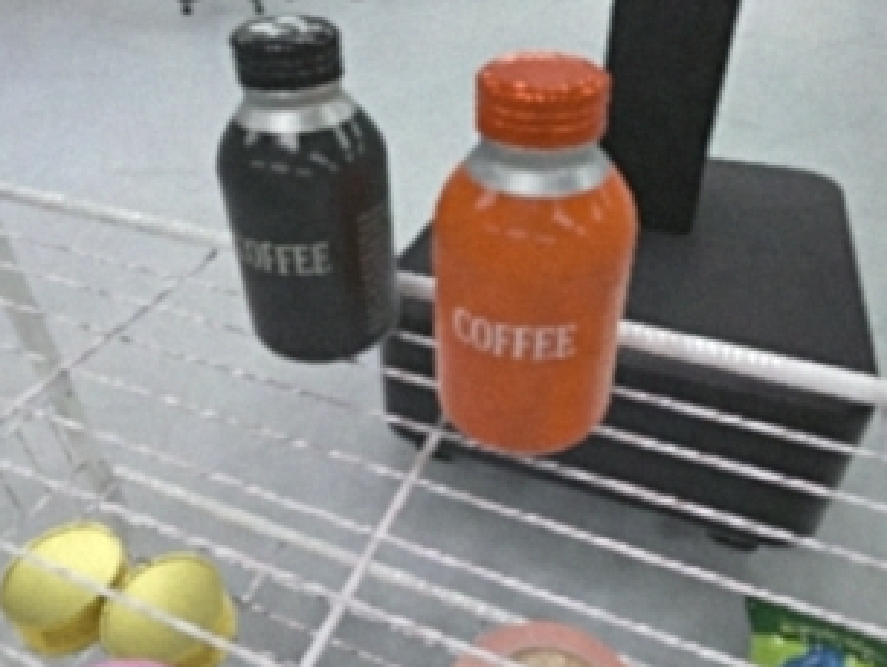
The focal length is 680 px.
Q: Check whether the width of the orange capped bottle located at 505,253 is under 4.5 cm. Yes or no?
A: No.
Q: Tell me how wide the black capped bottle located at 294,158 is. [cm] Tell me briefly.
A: Measured across, the black capped bottle located at 294,158 comes to 6 cm.
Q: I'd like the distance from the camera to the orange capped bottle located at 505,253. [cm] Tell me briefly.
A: The distance between the lens and the orange capped bottle located at 505,253 is 19 cm.
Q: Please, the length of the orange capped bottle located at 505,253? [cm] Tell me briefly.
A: The estimate for the length of the orange capped bottle located at 505,253 is 13 cm.
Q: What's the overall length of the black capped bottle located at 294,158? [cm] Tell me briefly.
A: End to end, the black capped bottle located at 294,158 spans about 13 cm.
